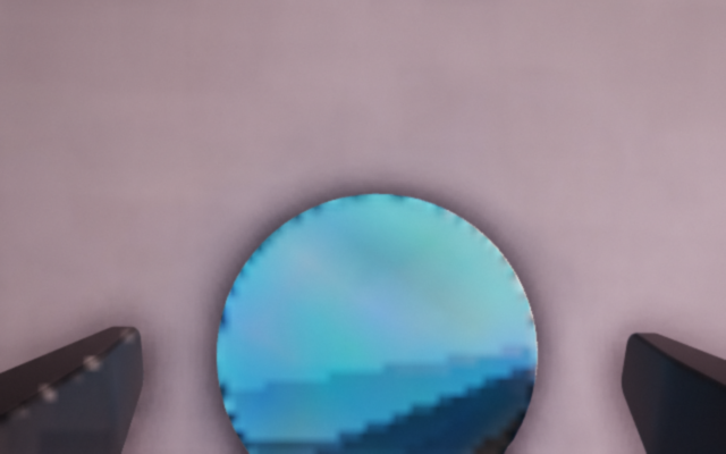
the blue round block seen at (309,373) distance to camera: 11cm
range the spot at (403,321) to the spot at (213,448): 4cm
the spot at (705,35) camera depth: 13cm
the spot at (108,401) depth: 9cm
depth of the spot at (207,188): 12cm
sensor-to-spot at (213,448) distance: 12cm
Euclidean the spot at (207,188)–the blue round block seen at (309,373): 4cm
